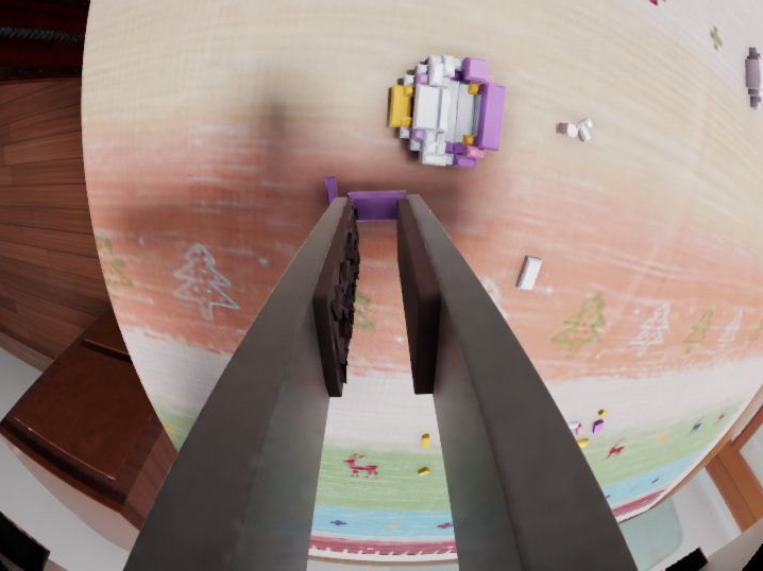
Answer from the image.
[request] Measure how far the long white brick seen at (x=529, y=261) is from the gripper's fingertips. Measure in metres. Use a full sentence.
[reply] The gap between the jaw tips and the long white brick seen at (x=529, y=261) is about 0.084 m.
